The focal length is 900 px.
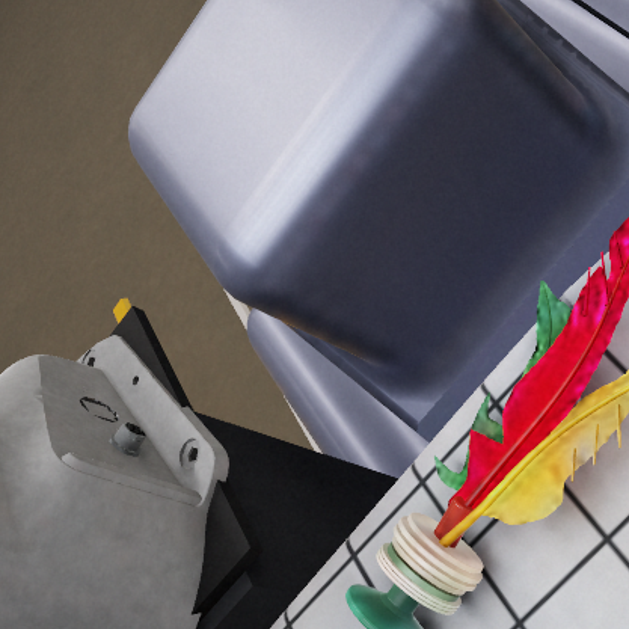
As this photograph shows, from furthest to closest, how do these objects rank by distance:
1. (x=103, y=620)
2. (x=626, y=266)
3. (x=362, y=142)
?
(x=362, y=142), (x=103, y=620), (x=626, y=266)

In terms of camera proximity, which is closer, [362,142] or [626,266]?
[626,266]

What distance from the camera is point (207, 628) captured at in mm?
446

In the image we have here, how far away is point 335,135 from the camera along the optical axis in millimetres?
465

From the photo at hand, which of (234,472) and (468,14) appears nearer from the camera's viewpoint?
(468,14)

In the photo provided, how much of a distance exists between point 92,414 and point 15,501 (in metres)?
0.095

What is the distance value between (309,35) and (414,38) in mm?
70

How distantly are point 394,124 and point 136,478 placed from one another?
218 mm

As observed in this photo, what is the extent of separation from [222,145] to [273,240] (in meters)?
0.075

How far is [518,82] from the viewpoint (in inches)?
19.01

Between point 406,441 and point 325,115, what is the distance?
451 mm

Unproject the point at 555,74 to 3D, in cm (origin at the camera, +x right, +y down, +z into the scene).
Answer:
(13.4, -13.3, 50.7)

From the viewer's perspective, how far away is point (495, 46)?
18.31 inches

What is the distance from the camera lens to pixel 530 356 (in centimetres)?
36.7

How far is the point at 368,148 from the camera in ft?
1.530

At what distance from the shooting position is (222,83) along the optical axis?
541 millimetres

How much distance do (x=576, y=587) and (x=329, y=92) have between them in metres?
0.275

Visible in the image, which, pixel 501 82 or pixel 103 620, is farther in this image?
pixel 501 82

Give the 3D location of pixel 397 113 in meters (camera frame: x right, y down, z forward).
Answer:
(0.042, -0.100, 0.462)

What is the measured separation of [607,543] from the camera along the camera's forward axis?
31.6cm

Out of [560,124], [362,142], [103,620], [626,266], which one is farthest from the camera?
[560,124]

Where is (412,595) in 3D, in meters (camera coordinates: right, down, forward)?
(0.036, 0.104, 0.326)

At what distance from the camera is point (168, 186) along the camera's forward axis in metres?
0.551
